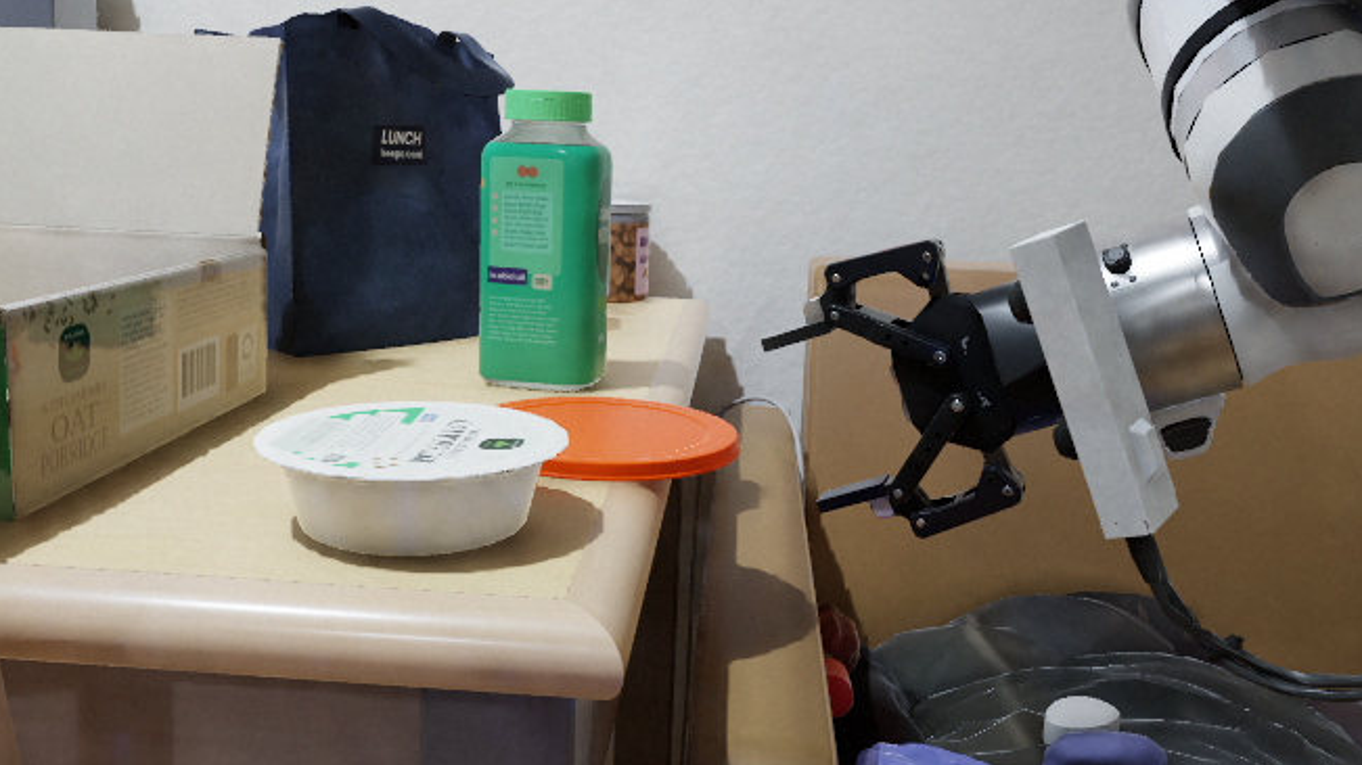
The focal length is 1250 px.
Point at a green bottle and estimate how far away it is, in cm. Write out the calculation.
Position in the image: (549, 316)
Endpoints: (544, 390), (547, 121)
Span in the image = √((547 − 544)² + (390 − 121)²) = 269 px
Real span ≈ 17.9 cm
Depth = focal length × real span ÷ span in the image = 1250 × 17.9 ÷ 269 = 83.2 cm
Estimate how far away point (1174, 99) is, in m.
0.53
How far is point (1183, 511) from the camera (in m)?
1.09
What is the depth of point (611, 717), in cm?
68.0
